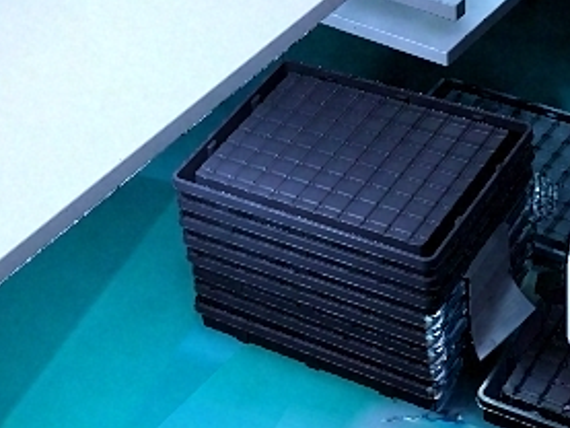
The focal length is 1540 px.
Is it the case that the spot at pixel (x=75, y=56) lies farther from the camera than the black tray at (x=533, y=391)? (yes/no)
No

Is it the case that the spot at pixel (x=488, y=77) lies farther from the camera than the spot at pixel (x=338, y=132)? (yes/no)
Yes

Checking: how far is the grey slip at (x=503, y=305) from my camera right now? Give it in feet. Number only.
5.0

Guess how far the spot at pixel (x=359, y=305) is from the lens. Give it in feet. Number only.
4.8

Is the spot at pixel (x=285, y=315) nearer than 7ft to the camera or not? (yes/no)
Yes

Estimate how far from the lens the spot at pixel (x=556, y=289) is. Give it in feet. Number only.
4.6

